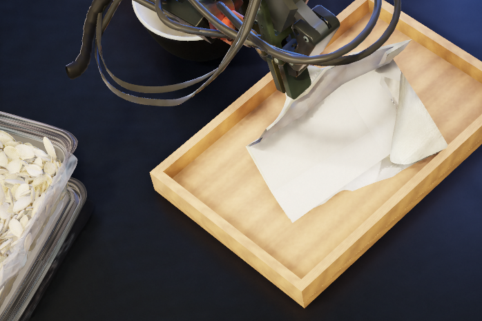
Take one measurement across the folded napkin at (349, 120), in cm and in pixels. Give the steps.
Real span ≈ 14.6 cm
Edge pixels: (255, 164), (415, 91)
Span in pixels = sqrt((415 - 255)^2 + (164 - 91)^2) = 176 px
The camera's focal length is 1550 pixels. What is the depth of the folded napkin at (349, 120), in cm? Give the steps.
Distance from the camera = focal length * real span / span in pixels = 1550 * 14.6 / 176 = 128.6 cm
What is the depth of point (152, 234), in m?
1.297
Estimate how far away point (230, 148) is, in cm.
133.2
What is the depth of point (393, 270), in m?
1.247
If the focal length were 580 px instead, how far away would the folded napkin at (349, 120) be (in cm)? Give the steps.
Distance from the camera = focal length * real span / span in pixels = 580 * 14.6 / 176 = 48.1 cm
